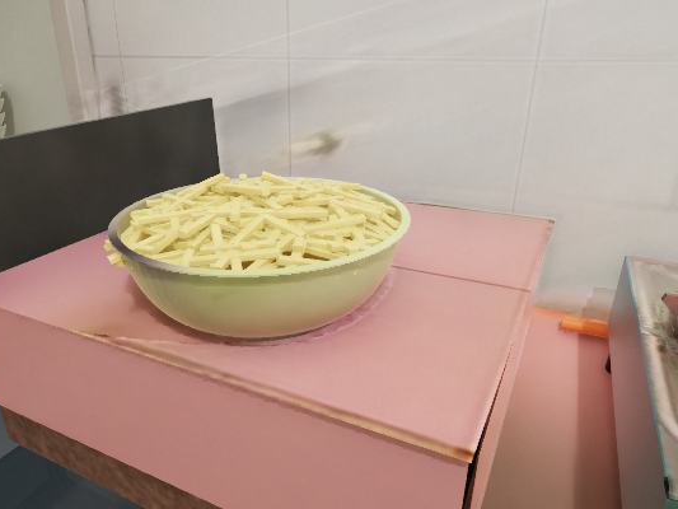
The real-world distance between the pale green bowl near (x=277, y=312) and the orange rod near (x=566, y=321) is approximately 40.6 centimetres.
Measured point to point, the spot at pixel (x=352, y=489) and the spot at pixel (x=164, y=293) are 16.6 centimetres apart.
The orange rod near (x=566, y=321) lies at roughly 58.3 centimetres from the camera.
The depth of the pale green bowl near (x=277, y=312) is 30.8 centimetres.
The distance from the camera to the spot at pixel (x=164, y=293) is 31.3 centimetres.
